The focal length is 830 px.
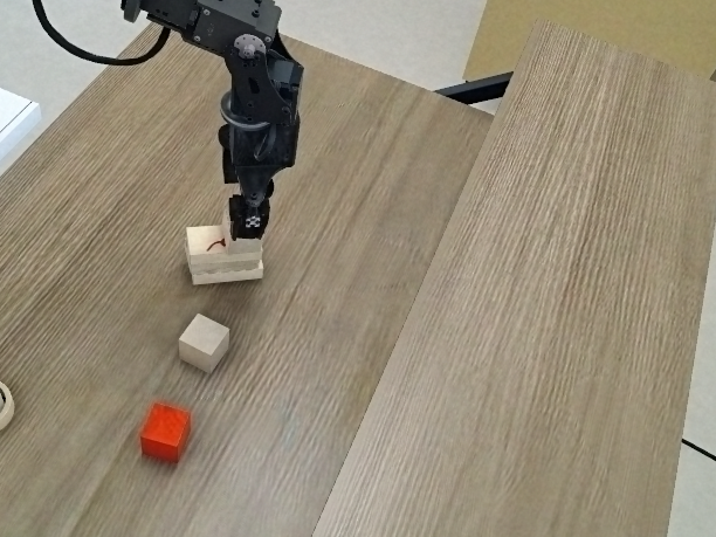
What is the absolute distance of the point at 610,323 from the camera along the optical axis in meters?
0.602

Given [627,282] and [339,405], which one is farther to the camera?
[339,405]

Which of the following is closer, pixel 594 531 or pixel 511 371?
pixel 594 531

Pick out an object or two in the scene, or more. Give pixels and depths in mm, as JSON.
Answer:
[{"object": "cream block", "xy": [212, 341], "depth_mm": 662}, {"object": "red cube", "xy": [166, 427], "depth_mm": 612}]

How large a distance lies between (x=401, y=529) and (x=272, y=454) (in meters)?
0.183

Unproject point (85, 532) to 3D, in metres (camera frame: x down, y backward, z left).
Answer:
(0.187, -0.588, 0.193)

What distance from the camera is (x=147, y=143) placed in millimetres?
818

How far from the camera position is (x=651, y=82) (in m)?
0.781

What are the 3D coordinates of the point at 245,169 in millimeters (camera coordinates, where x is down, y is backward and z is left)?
(-73, -609, 83)

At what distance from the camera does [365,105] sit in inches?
35.41

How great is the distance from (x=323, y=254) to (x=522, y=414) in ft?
0.937

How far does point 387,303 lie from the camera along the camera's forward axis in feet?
2.451

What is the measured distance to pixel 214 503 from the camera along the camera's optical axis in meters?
0.614

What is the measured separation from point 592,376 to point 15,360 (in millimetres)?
441

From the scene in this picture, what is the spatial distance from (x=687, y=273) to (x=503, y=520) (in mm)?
265

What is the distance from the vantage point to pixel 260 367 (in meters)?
0.688

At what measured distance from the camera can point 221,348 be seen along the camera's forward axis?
673 millimetres

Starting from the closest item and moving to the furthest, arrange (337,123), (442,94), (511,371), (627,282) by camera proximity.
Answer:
(511,371) < (627,282) < (337,123) < (442,94)
